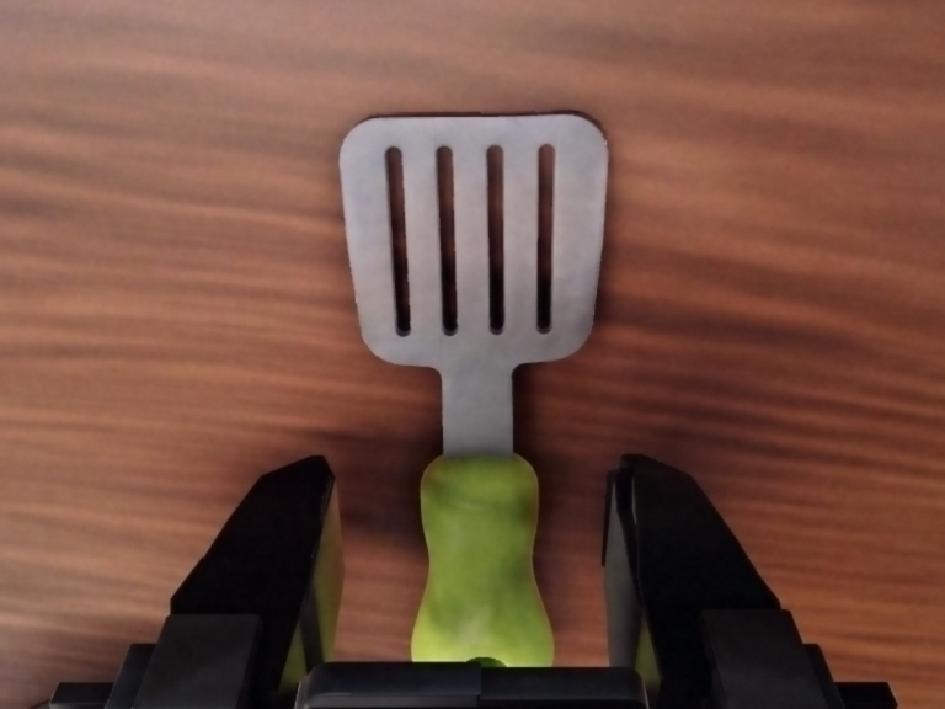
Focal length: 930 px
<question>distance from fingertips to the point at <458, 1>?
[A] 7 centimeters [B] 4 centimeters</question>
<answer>[A] 7 centimeters</answer>
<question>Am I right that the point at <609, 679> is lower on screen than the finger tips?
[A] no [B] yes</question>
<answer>[B] yes</answer>
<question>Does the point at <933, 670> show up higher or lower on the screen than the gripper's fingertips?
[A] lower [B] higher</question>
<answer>[A] lower</answer>
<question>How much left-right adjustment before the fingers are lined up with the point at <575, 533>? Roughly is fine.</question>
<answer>right: 2 centimeters</answer>
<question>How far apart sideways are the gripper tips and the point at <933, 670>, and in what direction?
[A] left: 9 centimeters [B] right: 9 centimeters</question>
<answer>[B] right: 9 centimeters</answer>
